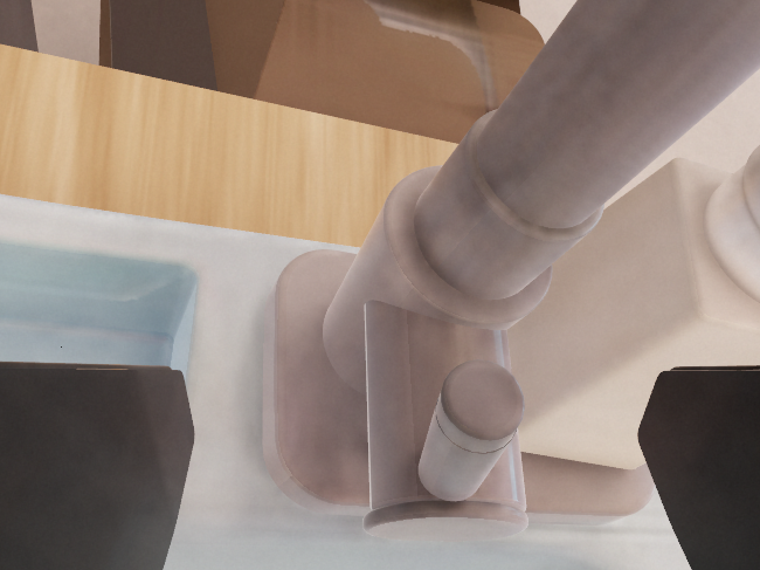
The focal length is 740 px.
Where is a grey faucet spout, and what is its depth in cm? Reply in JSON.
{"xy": [595, 115], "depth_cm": 8.1}
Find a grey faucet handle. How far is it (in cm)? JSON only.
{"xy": [461, 418], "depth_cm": 7.5}
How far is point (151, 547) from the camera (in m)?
0.076
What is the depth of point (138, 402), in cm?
7.0
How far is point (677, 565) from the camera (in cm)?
16.8
